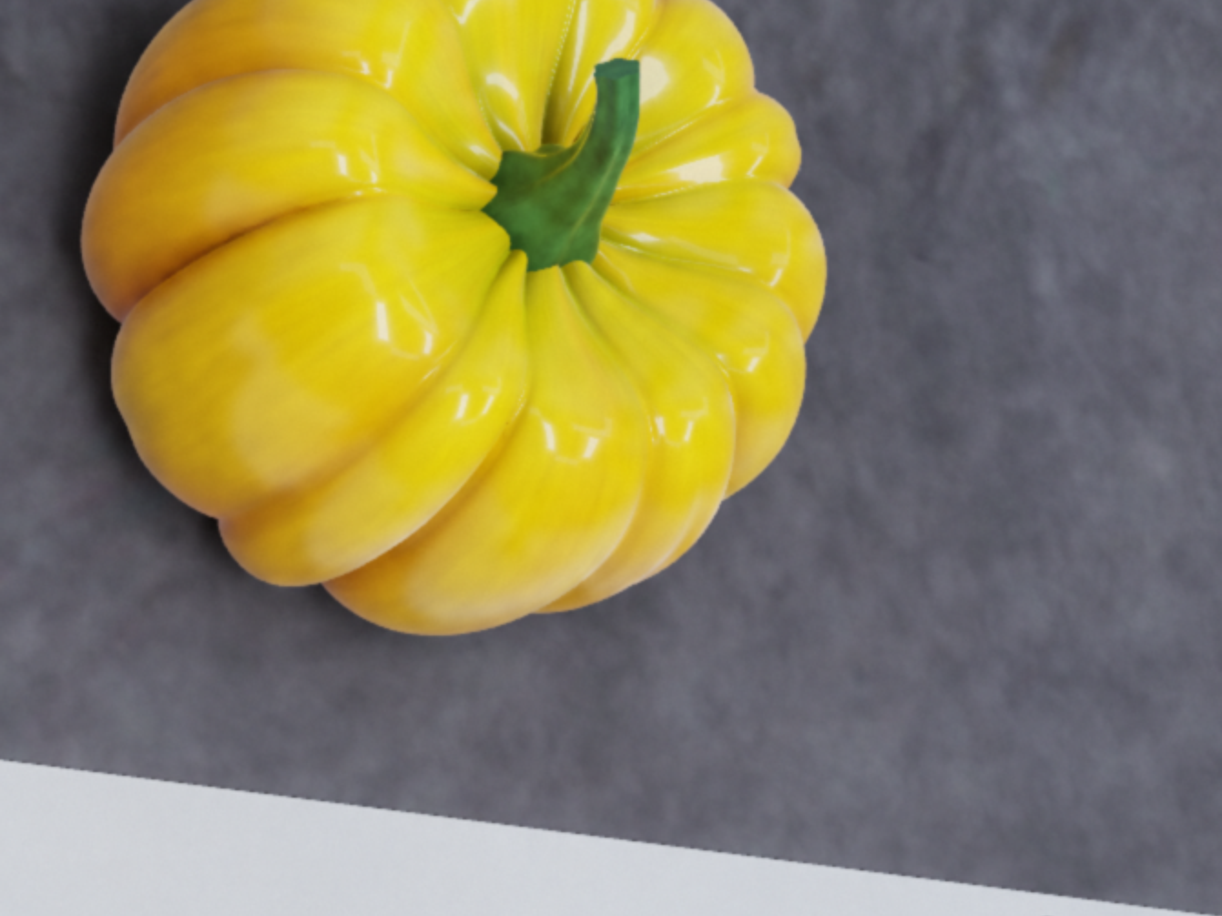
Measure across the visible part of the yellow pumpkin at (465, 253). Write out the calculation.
True size: about 7.5 cm
Edges: (118, 334), (793, 178)
Size in pixels = sqrt((793 - 118)^2 + (334 - 178)^2) = 693 px
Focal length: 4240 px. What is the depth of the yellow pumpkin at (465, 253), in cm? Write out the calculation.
Depth = focal length * true size / size in pixels = 4240 * 7.5 / 693 = 45.9 cm
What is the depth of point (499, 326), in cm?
43.6
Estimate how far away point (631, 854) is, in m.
0.488
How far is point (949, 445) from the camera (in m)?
0.530
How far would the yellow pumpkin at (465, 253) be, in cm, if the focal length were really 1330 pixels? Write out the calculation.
Depth = focal length * true size / size in pixels = 1330 * 7.5 / 693 = 14.4 cm
